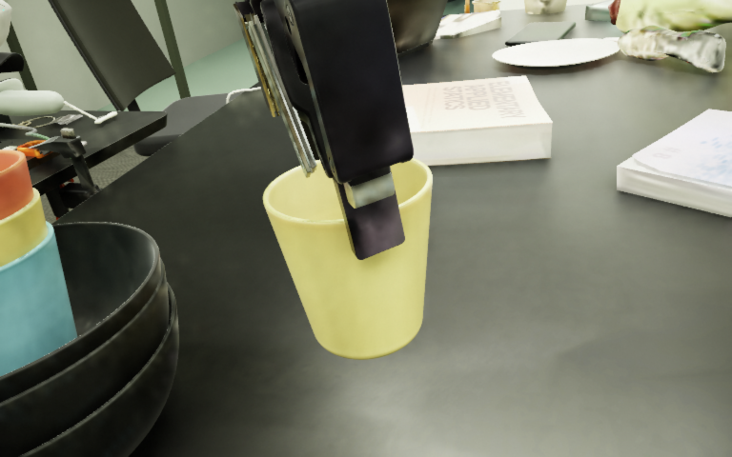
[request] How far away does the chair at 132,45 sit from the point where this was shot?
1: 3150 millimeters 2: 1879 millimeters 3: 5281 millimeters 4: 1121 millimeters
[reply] 2
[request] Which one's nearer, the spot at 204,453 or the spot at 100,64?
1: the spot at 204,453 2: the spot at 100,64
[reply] 1
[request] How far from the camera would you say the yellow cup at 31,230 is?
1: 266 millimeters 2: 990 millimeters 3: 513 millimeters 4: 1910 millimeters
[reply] 1
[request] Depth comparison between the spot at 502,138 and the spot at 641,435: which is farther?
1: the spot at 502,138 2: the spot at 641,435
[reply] 1
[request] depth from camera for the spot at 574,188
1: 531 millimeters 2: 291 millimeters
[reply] 1
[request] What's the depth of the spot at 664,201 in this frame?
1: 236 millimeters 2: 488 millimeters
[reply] 2
